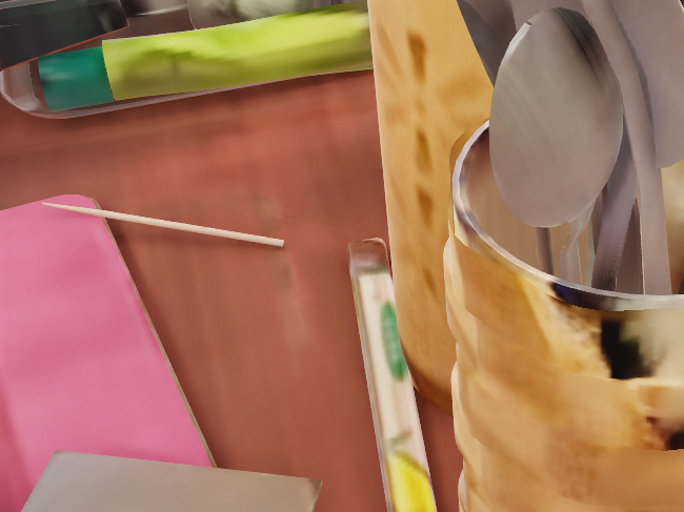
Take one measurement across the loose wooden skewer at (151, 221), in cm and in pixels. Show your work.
True size ≈ 8.9 cm
Endpoints: (42, 203), (283, 243)
Size in the image = sqrt((283 - 42)^2 + (243 - 203)^2) = 244 px
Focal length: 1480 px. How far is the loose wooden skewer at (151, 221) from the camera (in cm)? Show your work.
Distance from the camera = focal length * true size / size in the image = 1480 * 8.9 / 244 = 54.0 cm
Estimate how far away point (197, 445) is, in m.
0.444
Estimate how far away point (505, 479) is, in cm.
34.1
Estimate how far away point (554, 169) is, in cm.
28.1
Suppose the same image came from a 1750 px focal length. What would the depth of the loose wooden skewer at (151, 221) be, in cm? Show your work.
Distance from the camera = focal length * true size / size in the image = 1750 * 8.9 / 244 = 63.8 cm
